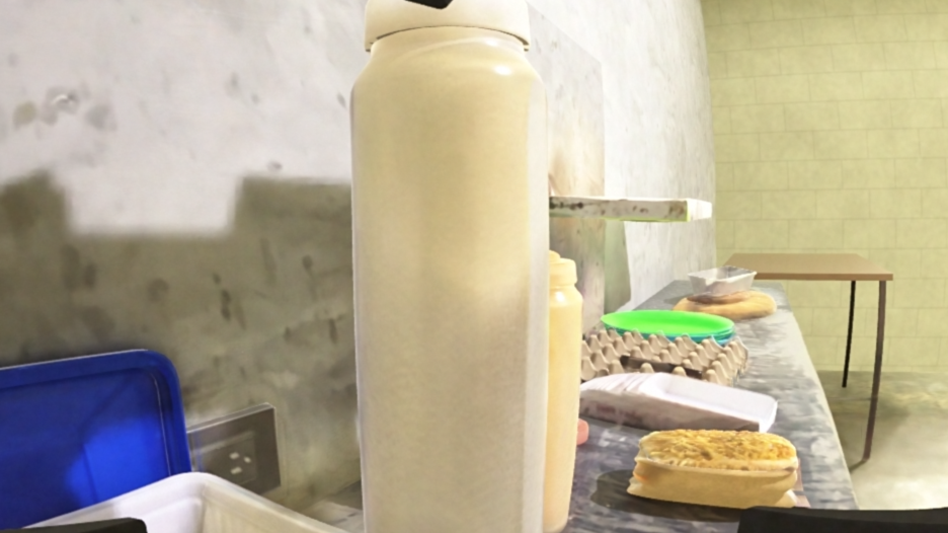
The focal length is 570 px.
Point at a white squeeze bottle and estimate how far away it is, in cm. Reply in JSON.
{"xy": [412, 129], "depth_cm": 16.0}
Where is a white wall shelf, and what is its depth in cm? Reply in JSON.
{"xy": [638, 212], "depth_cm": 77.6}
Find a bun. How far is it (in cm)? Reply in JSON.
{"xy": [677, 456], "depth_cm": 43.9}
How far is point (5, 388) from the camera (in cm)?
26.1
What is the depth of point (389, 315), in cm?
16.4
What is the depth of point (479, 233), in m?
0.16
